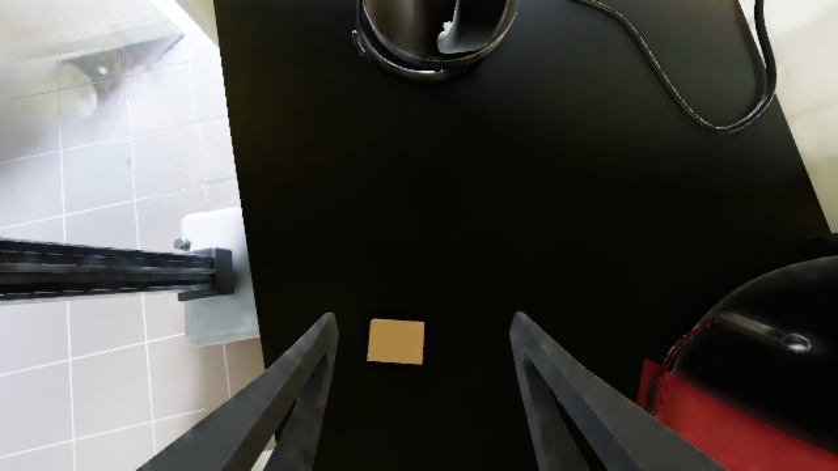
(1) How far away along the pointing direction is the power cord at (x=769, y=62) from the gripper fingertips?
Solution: About 25.2 centimeters.
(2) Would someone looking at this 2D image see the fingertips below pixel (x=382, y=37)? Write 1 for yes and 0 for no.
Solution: 1.
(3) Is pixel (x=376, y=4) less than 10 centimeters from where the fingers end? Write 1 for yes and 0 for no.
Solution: 0
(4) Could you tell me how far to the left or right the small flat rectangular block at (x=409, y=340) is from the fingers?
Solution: Left: 1.1 centimeters.
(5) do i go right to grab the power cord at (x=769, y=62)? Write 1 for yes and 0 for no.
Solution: 1
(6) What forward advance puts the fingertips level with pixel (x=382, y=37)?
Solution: About 25.1 centimeters.
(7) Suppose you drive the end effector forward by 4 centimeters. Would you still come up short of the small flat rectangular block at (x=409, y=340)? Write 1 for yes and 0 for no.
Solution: 1
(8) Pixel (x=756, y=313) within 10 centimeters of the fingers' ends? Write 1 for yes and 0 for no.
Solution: 0
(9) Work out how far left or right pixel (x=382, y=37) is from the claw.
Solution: Left: 3.7 centimeters.
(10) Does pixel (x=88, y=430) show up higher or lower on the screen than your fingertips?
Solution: Lower.
